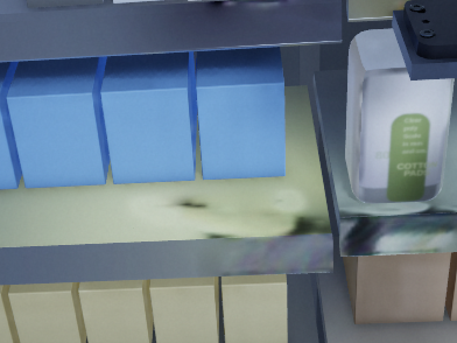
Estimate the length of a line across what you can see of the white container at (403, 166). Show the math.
Actual span: about 10.0 cm
Opposite edges: (346, 114), (449, 118)
Span in the image = sqrt((449 - 346)^2 + (118 - 114)^2) = 103 px
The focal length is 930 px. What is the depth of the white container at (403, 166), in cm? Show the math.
Depth = focal length * actual span / span in the image = 930 * 10.0 / 103 = 90.3 cm
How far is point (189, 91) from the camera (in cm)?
98.1
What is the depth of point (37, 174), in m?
1.019
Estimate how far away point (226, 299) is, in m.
1.120
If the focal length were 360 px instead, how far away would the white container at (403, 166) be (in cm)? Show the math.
Depth = focal length * actual span / span in the image = 360 * 10.0 / 103 = 35.0 cm
